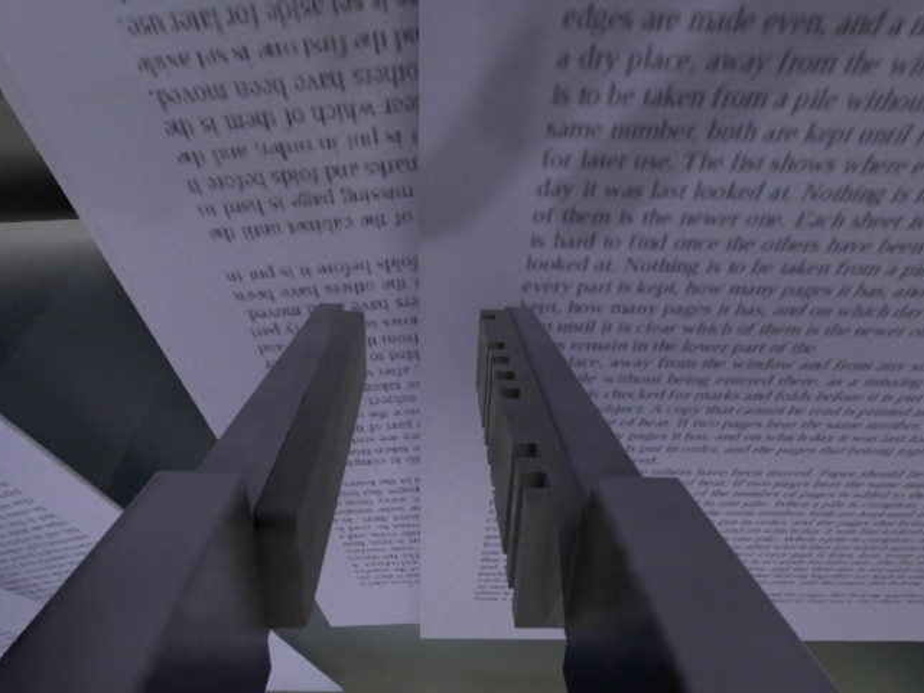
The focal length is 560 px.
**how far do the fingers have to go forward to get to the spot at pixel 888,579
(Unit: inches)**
2.5 in

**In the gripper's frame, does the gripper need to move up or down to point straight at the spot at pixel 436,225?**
up

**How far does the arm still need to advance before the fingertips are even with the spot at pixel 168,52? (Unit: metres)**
0.018 m

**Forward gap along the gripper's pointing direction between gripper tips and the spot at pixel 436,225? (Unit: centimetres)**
2.0 cm

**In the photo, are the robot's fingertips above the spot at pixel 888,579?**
yep

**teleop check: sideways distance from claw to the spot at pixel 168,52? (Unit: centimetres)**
3.8 cm to the left

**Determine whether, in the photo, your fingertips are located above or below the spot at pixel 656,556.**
above

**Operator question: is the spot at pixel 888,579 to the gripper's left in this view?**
nope

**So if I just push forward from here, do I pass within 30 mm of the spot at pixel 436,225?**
yep

